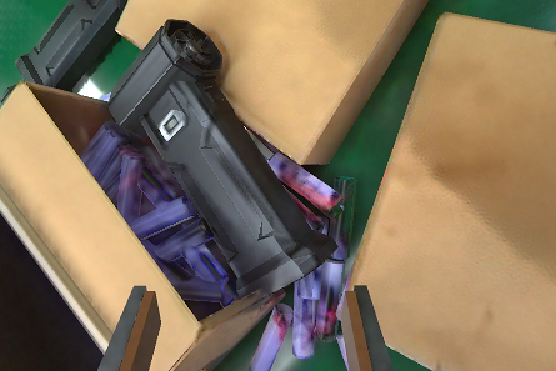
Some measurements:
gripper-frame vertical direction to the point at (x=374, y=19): up
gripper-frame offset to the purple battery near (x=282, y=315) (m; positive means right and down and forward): (+0.014, +0.122, +0.095)
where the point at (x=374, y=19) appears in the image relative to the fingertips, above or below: above
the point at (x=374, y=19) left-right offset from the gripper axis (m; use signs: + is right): +0.060
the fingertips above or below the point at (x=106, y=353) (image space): above
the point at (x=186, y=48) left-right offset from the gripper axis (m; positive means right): -0.040
